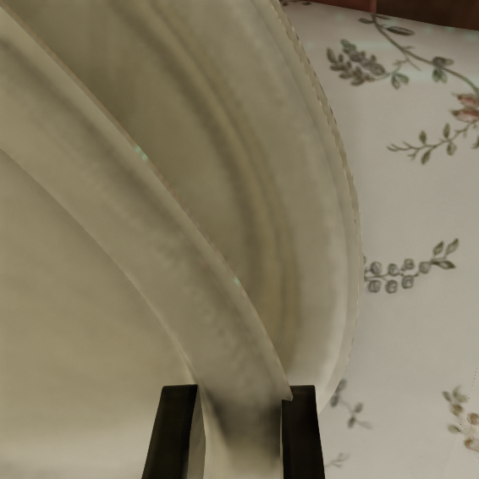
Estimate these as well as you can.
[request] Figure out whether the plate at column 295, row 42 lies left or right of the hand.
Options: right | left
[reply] right
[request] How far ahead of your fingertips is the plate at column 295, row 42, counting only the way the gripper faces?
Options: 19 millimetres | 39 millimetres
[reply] 39 millimetres
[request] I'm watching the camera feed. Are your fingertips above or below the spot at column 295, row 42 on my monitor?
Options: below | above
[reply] below
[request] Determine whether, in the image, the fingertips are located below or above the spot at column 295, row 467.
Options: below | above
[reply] above
